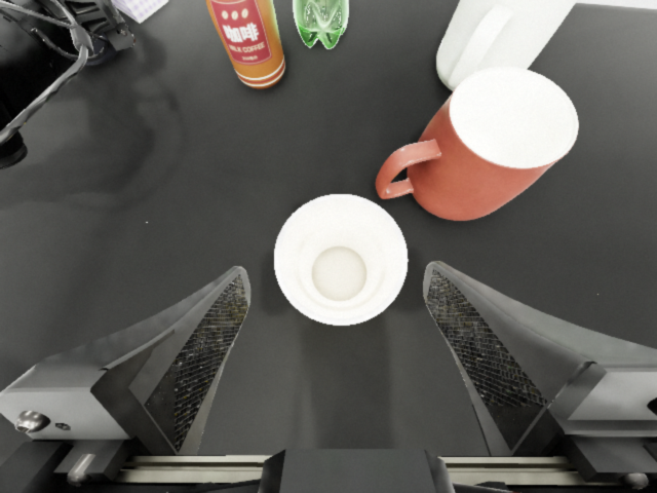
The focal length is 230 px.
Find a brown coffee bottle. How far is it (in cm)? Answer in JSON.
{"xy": [255, 28], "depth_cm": 20.5}
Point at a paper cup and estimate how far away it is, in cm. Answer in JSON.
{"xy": [337, 251], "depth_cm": 20.6}
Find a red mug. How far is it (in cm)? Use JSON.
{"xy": [525, 118], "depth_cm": 17.5}
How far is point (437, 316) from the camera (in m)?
0.104
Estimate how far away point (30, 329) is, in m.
0.210
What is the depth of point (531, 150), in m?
0.178
